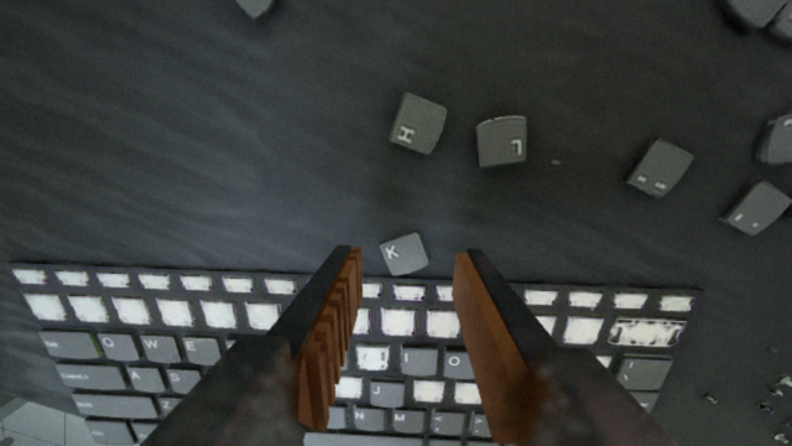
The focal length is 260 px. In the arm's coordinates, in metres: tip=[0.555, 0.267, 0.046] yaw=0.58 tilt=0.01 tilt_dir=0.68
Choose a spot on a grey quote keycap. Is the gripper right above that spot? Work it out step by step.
Grey quote keycap: at (764, 212)
Going straight down, the gripper lands at: (407, 241)
Gap right in the picture ≈ 0.120 m
Gap up in the picture ≈ 0.016 m
Picture right, in the arm's axes = (cos(yaw), sin(yaw)) = (cos(0.58), sin(0.58)) = (0.836, 0.548)
Picture up, in the arm's axes = (-sin(yaw), cos(yaw)) = (-0.548, 0.836)
Move = gap right × picture right + gap up × picture up = 0.120 × (0.836, 0.548) + 0.016 × (-0.548, 0.836) = (0.092, 0.079) m
New position = tip + move = (0.555, 0.267) + (0.092, 0.079) = (0.647, 0.346) m
Length of the move = √(0.092² + 0.079²) = 0.121 m
Lined up (within 0.02 m)? 0.121 ≥ 0.02, so no
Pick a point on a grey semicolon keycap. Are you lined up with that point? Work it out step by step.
Grey semicolon keycap: at (652, 167)
Going straight down, the gripper lands at: (407, 241)
Gap right in the picture ≈ 0.079 m
Gap up in the picture ≈ 0.029 m
Picture right, in the arm's axes = (cos(yaw), sin(yaw)) = (cos(0.58), sin(0.58)) = (0.836, 0.548)
Picture up, in the arm's axes = (-sin(yaw), cos(yaw)) = (-0.548, 0.836)
Move = gap right × picture right + gap up × picture up = 0.079 × (0.836, 0.548) + 0.029 × (-0.548, 0.836) = (0.050, 0.068) m
New position = tip + move = (0.555, 0.267) + (0.050, 0.068) = (0.605, 0.335) m
Length of the move = √(0.050² + 0.068²) = 0.084 m
Lined up (within 0.02 m)? 0.084 ≥ 0.02, so no
